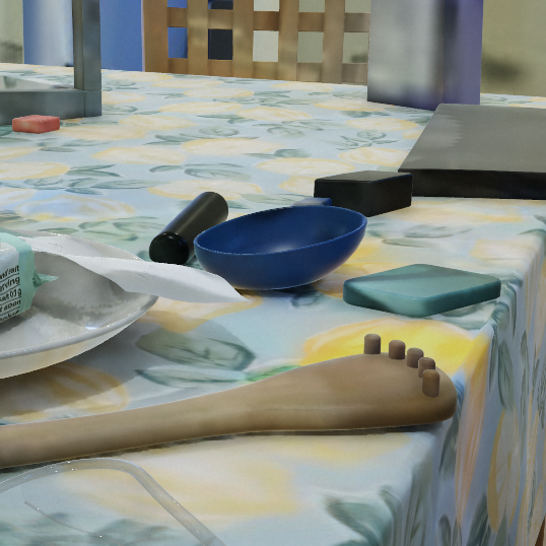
Question: 90cm — is the wooden server @ (310, 388) closer than that to the camera?
Answer: yes

Question: Calculate the distance from the wooden server @ (310, 388) to the blue utensil @ (278, 257).
Answer: 16.8cm

Question: Tell me how much more distant the black rectangular slab @ (469, 158) is than the blue utensil @ (278, 257).
Answer: 30.1cm

Question: How far is point (58, 165) from where the picture was taken?
Answer: 103.2cm

Question: Between point (52, 223) and point (173, 432), which is nearer the lens?
Answer: point (173, 432)

Question: How far off is point (279, 378) from whoever took this picture?
Answer: 54.6cm

